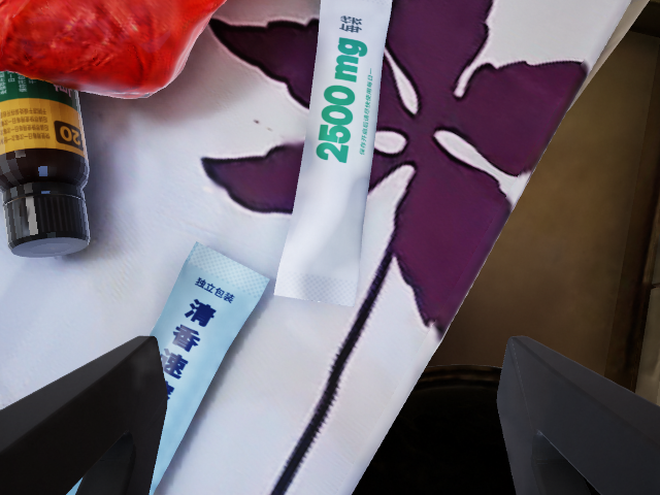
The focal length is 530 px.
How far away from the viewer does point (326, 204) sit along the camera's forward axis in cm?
15.2

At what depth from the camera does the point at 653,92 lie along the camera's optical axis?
32.06 inches

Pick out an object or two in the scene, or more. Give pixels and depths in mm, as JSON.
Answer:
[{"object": "white stick sachet", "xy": [317, 211], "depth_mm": 152}]

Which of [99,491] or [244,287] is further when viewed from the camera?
[244,287]

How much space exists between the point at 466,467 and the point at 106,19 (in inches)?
19.00

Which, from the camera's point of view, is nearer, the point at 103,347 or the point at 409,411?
the point at 103,347

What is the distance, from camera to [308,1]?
0.562 ft

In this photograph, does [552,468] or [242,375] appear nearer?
[552,468]

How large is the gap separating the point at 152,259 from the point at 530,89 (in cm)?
12.8

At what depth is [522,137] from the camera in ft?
0.53

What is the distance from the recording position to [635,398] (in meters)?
0.06

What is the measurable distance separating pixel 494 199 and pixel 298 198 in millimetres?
59

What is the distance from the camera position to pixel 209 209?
157 millimetres

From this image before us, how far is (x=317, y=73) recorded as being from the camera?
0.16 metres

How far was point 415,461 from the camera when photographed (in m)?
0.50

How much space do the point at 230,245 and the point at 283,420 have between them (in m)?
0.05

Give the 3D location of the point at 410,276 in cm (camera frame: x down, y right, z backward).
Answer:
(0.9, 2.4, -15.4)

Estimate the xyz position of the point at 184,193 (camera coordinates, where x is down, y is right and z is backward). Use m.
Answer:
(-0.016, -0.044, -0.158)
